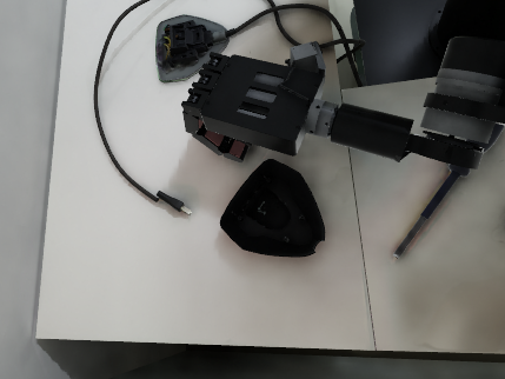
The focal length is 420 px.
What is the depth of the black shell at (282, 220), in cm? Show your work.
True size: about 13.3 cm
Edge pixels: (241, 187), (315, 247)
Size in the image = sqrt((315 - 241)^2 + (247 - 187)^2) = 95 px
Depth = focal length * true size / size in the image = 420 * 13.3 / 95 = 58.8 cm
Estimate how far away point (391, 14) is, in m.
1.03
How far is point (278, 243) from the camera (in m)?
0.60
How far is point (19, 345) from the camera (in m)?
0.66
